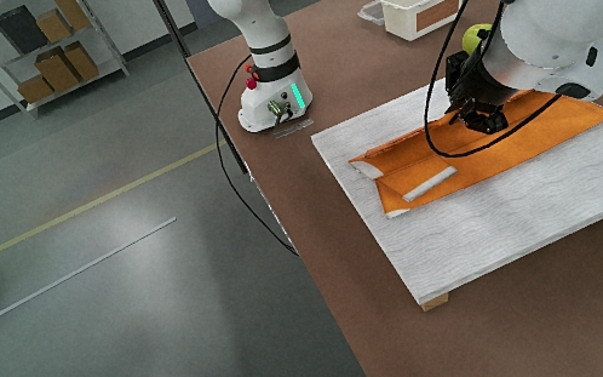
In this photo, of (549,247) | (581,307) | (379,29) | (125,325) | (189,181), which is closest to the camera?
(581,307)

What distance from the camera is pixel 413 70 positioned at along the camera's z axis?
1009 millimetres

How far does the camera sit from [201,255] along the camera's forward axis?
1709 millimetres

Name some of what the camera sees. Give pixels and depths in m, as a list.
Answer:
- board (490, 228): 0.501 m

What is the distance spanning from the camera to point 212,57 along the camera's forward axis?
147.4 centimetres

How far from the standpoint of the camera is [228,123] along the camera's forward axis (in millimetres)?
1079

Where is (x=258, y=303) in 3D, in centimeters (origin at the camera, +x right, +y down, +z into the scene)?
(-17.6, 47.0, 144.8)

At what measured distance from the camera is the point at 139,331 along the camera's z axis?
1503 millimetres

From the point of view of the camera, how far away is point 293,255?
156.8cm

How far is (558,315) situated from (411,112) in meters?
0.426

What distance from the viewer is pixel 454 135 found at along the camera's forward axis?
64.1cm

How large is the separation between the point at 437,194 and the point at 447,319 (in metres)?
0.187

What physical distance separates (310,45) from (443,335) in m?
1.094

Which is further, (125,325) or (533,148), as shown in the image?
(125,325)

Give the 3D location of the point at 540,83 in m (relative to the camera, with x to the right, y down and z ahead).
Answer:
(0.251, -0.111, 0.375)

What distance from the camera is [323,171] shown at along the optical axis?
0.818 meters

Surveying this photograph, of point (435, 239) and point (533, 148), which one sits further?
point (533, 148)

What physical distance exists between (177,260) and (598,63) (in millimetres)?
1706
